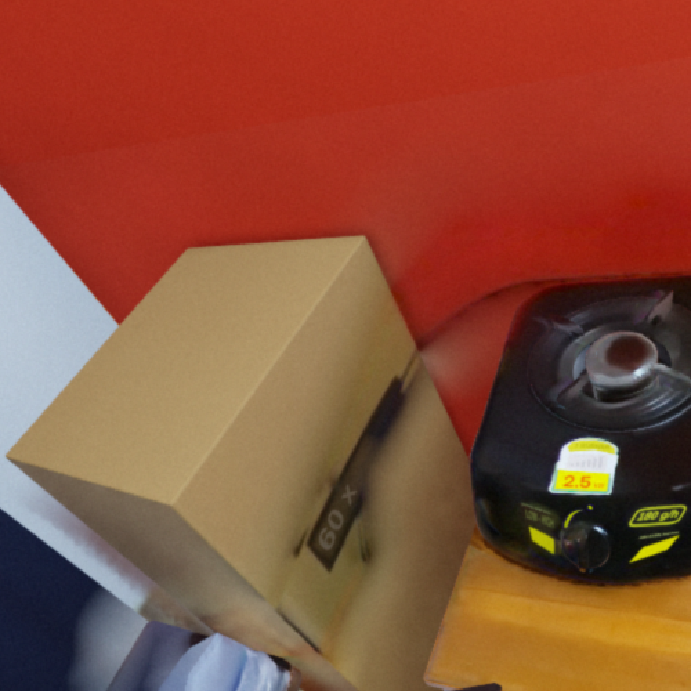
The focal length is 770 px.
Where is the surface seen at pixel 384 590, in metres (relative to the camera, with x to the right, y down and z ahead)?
(0.072, 0.452, 1.365)

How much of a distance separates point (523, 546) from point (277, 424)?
41.1 cm

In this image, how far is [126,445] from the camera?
108.7cm

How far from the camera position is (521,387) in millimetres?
945

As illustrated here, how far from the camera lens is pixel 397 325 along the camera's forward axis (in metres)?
1.317

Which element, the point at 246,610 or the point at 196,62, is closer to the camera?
the point at 196,62

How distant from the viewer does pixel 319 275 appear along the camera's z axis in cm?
119.6

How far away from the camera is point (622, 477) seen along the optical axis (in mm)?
795

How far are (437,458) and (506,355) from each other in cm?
51.4

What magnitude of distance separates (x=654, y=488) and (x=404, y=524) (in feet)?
2.250

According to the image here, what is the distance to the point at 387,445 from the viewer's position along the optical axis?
1328mm

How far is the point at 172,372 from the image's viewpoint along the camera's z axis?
3.836 ft

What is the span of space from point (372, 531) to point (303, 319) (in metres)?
0.414

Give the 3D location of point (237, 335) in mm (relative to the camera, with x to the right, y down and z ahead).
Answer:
(-156, -8, 1171)

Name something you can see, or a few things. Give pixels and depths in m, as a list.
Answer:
- black gas stove (524,494): 0.836 m

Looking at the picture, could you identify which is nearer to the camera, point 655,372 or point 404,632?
point 655,372

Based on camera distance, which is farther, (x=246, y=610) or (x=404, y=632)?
(x=404, y=632)

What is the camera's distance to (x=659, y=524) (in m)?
0.757
